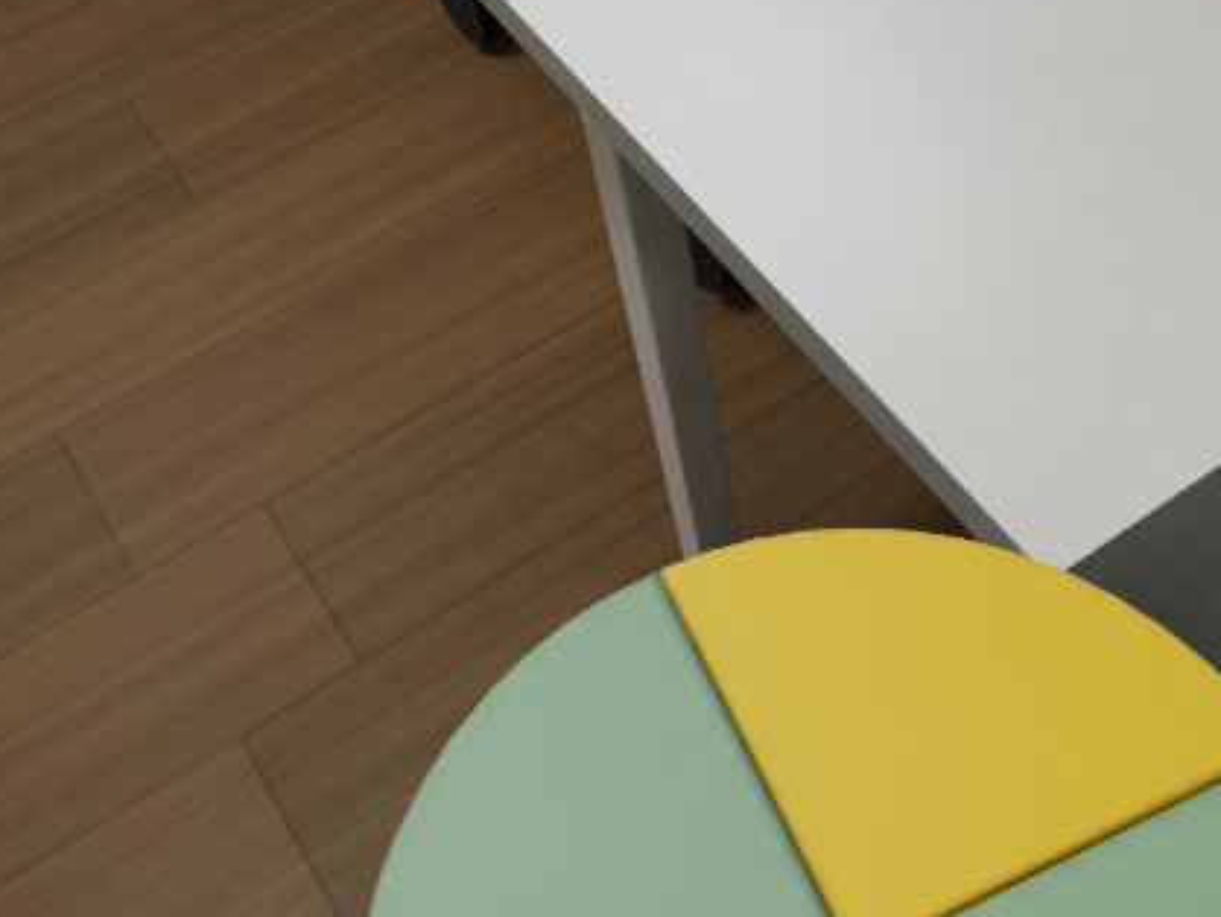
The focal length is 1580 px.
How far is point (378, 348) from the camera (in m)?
1.608
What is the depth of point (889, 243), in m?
0.627
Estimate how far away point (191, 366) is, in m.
1.619
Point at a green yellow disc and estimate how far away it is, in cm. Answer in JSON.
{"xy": [676, 898], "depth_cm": 13.4}
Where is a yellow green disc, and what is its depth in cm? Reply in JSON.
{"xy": [933, 740], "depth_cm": 14.0}
